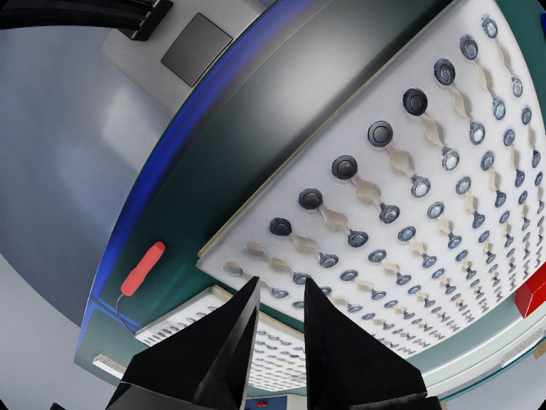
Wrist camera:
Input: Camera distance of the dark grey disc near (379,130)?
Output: I'd estimate 88 mm.
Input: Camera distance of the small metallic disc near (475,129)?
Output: I'd estimate 80 mm.
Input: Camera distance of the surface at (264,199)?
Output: I'd estimate 111 mm.
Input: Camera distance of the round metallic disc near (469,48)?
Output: I'd estimate 60 mm.
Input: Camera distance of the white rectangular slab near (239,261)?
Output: I'd estimate 136 mm.
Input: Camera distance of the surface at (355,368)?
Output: I'd estimate 40 mm.
